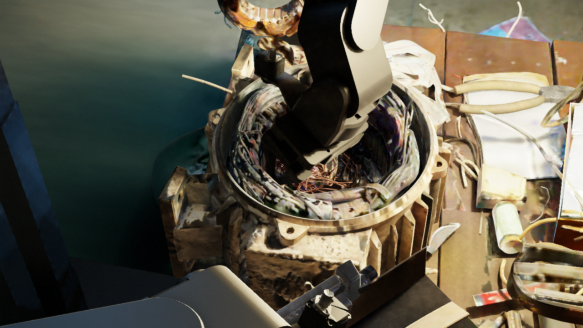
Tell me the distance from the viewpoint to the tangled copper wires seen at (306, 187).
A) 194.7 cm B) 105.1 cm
B)
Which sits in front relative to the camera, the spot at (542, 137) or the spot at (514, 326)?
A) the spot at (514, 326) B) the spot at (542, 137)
A)
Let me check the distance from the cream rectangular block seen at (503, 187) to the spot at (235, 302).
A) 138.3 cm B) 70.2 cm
B)
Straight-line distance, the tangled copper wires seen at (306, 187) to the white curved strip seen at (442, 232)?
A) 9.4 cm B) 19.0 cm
B)
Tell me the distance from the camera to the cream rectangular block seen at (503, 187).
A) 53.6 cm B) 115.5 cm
B)
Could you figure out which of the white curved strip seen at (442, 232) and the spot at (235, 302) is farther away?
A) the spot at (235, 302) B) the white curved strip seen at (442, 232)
B)
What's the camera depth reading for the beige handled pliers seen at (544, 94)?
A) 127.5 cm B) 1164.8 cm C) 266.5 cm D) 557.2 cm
A)
